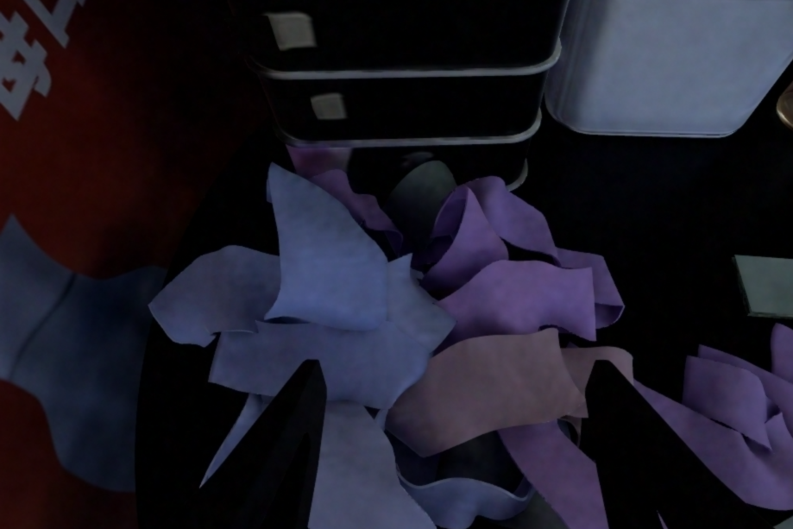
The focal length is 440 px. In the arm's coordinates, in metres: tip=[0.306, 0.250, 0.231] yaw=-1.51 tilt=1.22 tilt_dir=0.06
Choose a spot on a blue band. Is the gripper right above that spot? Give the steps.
Blue band: at (345, 269)
Going straight down, the gripper lands at: (448, 440)
Error right in the picture ≈ -0.054 m
Error up in the picture ≈ 0.077 m
Picture right, in the arm's axes = (cos(yaw), sin(yaw)) = (cos(-1.51), sin(-1.51)) = (0.061, -0.998)
Picture up, in the arm's axes = (-sin(yaw), cos(yaw)) = (0.998, 0.061)
Move = error right · picture right + error up · picture up = -0.054 · (0.061, -0.998) + 0.077 · (0.998, 0.061) = (0.074, 0.059) m
New position = tip + move = (0.306, 0.250) + (0.074, 0.059) = (0.380, 0.309) m
Length of the move = √(0.074² + 0.059²) = 0.095 m
Lined up (within 0.02 m)? 0.095 ≥ 0.02, so no
